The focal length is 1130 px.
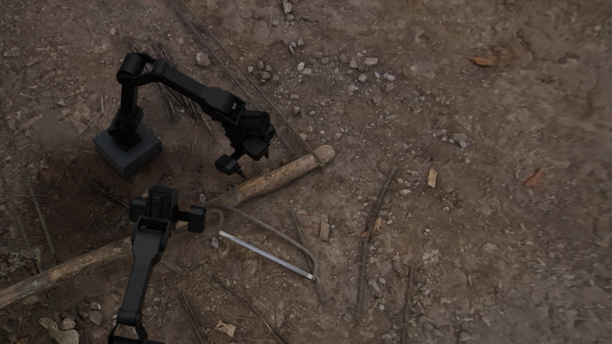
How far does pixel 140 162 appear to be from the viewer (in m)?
3.278

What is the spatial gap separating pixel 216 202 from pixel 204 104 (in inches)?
13.21

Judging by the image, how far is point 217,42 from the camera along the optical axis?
137.02 inches

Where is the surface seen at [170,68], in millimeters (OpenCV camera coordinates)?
(-348, -267, 2913)

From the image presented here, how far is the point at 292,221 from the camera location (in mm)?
3204

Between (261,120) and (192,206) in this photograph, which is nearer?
(192,206)

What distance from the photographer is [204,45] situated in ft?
11.515

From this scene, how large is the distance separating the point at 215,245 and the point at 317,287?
1.021 ft

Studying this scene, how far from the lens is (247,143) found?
302.1 centimetres

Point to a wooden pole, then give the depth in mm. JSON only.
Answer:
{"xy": [84, 264], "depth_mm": 2994}

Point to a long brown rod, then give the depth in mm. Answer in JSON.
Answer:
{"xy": [192, 12], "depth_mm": 3538}

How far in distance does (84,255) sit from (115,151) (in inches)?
14.80

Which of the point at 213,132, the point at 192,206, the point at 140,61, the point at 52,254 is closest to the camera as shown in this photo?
the point at 192,206

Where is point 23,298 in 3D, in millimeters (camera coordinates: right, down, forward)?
(-733, 327, 2932)

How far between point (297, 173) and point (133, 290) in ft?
2.746

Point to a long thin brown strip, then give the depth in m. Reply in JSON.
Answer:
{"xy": [384, 187], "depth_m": 3.239}

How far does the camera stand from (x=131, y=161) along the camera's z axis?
3.243 meters

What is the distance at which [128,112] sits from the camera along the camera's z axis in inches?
122.26

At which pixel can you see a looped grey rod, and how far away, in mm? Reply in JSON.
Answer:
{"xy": [271, 228], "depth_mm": 3139}

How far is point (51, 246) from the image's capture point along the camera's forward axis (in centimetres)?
314.9

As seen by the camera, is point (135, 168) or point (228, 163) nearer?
point (228, 163)
